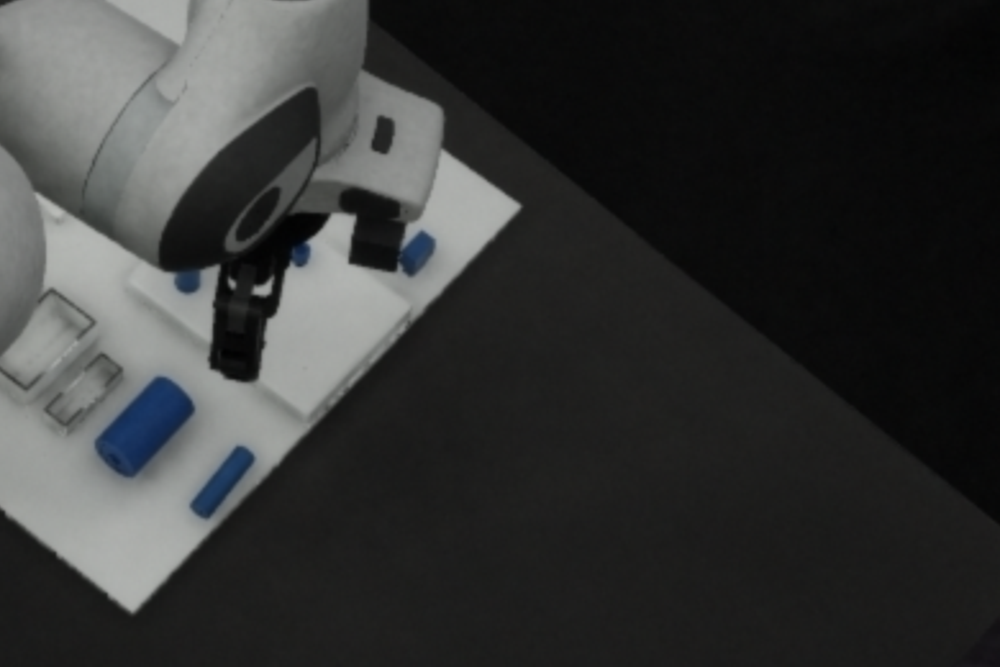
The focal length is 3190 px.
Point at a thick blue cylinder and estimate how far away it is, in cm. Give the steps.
Pixel: (160, 401)
Edge pixels: (107, 466), (181, 387)
Apparent size = sqrt((181 - 107)^2 + (466 - 387)^2) = 108 px
Real size ≈ 6.6 cm
Distance from the camera = focal length * real size / apparent size = 3190 * 6.6 / 108 = 194.9 cm
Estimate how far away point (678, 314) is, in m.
2.057
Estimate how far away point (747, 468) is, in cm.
200.1
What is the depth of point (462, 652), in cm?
192.6
